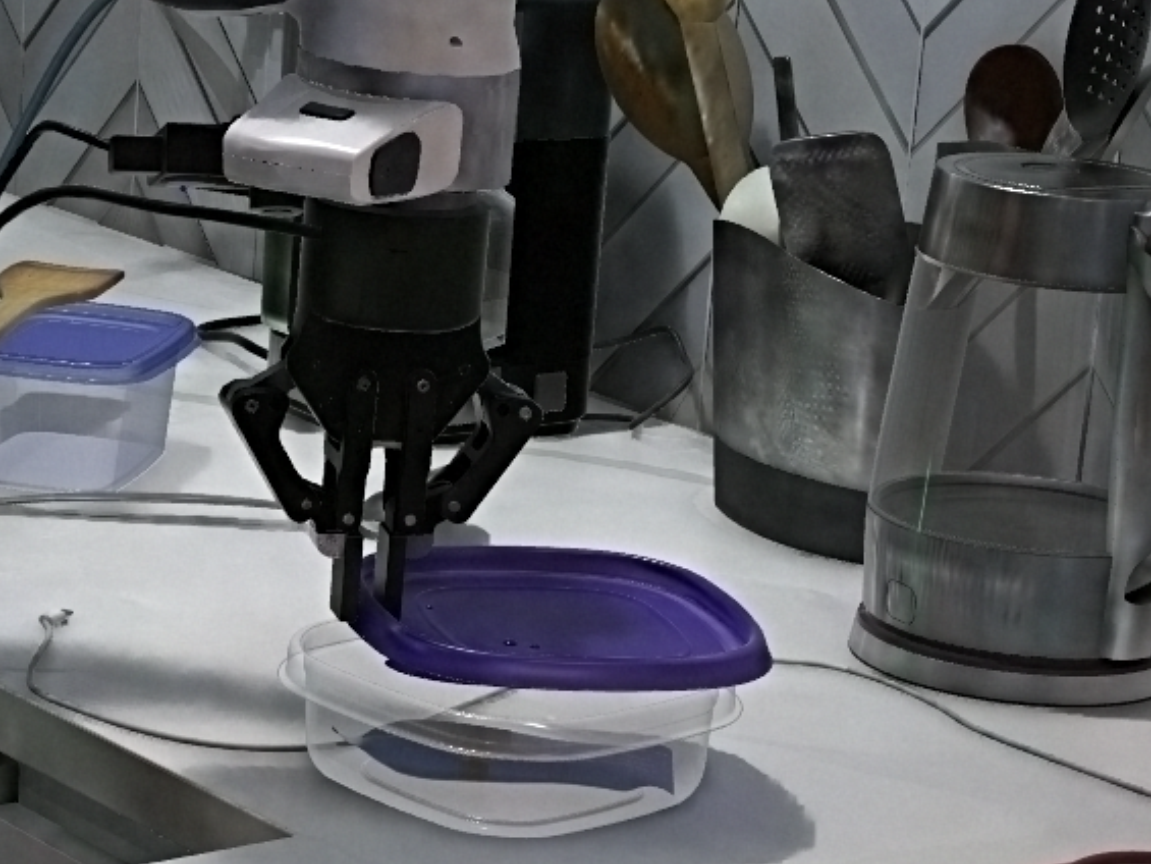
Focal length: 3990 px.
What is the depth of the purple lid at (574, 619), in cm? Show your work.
Physical span ≈ 16.8 cm
Endpoints: (358, 612), (757, 625)
Apparent span = √((757 - 358)² + (625 - 612)²) = 399 px
Distance from the camera = focal length × physical span / apparent span = 3990 × 16.8 / 399 = 168.0 cm
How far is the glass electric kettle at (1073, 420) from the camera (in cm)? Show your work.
Physical span ≈ 23.3 cm
Endpoints: (1029, 655), (1122, 163)
Apparent span = √((1122 - 1029)² + (655 - 163)²) = 501 px
Distance from the camera = focal length × physical span / apparent span = 3990 × 23.3 / 501 = 185.6 cm
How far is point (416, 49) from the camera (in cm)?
152.4
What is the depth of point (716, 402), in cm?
213.9
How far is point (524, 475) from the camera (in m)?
2.195
